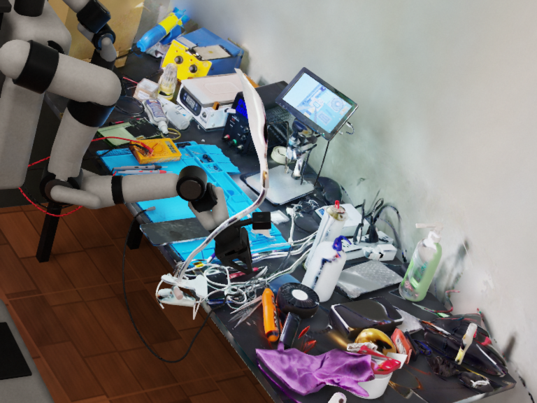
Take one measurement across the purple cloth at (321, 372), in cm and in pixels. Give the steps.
True span ≈ 21.2 cm
Opposite edges: (269, 371), (373, 373)
Apparent span = √((373 − 269)² + (373 − 371)²) = 104 px
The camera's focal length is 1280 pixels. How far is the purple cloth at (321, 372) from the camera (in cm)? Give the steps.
Distance from the camera = focal length × true span ÷ apparent span = 1280 × 21.2 ÷ 104 = 260.9 cm
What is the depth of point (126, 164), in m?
3.132
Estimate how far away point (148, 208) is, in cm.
298.3
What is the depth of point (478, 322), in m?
2.958
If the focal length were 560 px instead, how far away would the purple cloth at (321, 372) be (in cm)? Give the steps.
Distance from the camera = focal length × true span ÷ apparent span = 560 × 21.2 ÷ 104 = 114.2 cm
